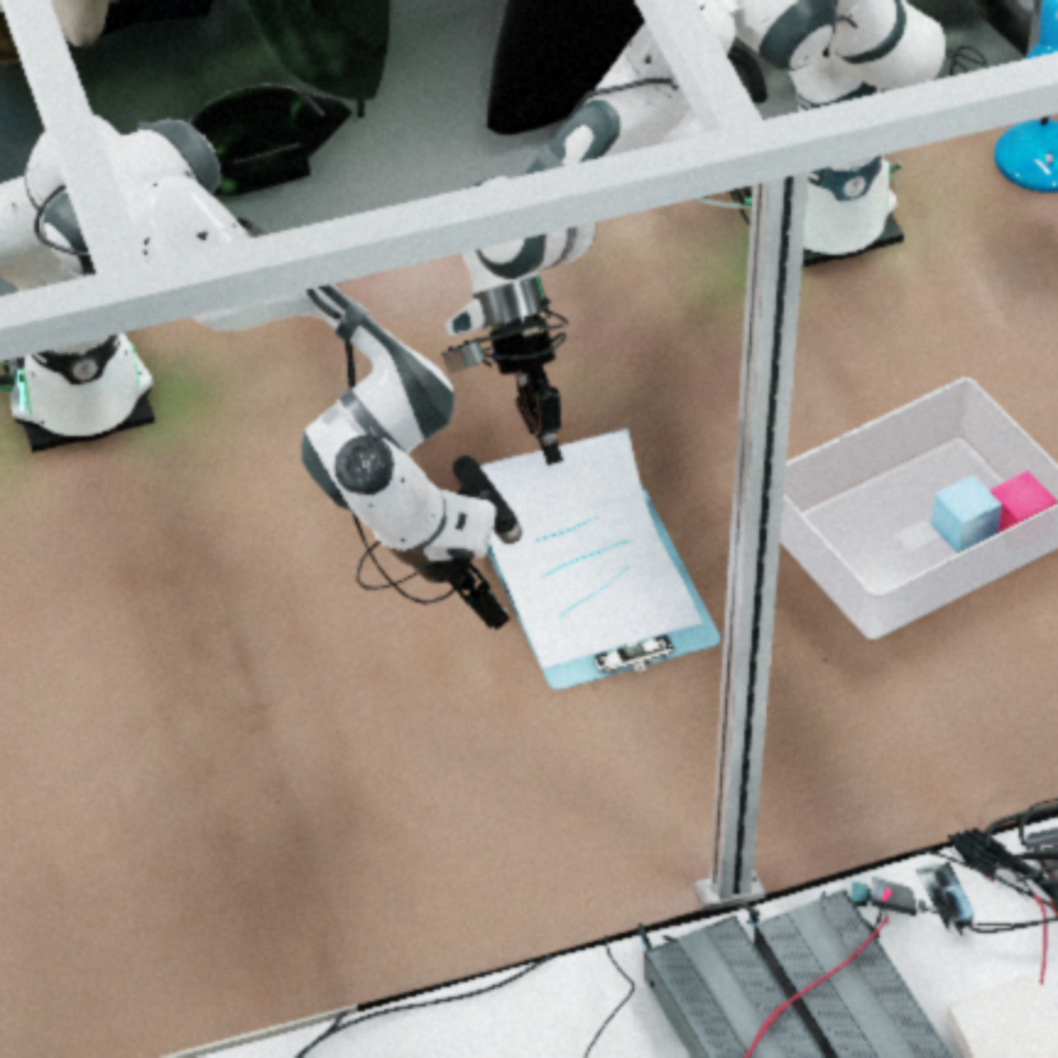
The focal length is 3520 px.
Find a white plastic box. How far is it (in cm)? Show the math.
Position in the image: (870, 554)
Edge pixels: (802, 565), (1040, 446)
Size in the image = sqrt((1040 - 802)**2 + (565 - 446)**2) = 266 px
Real size ~ 34.0 cm
Depth = focal length * real size / size in the image = 3520 * 34.0 / 266 = 449.9 cm
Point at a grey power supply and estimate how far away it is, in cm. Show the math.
Position in the image: (709, 975)
Edge pixels: (668, 1019), (763, 962)
Size in the image = sqrt((763 - 668)**2 + (1019 - 962)**2) = 111 px
Real size ~ 12.5 cm
Depth = focal length * real size / size in the image = 3520 * 12.5 / 111 = 396.4 cm
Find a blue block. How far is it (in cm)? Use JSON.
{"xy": [963, 505], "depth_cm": 441.2}
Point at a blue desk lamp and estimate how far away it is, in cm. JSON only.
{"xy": [1046, 145], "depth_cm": 488.6}
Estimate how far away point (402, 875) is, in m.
4.134
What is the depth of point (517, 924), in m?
4.086
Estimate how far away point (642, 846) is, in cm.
415.6
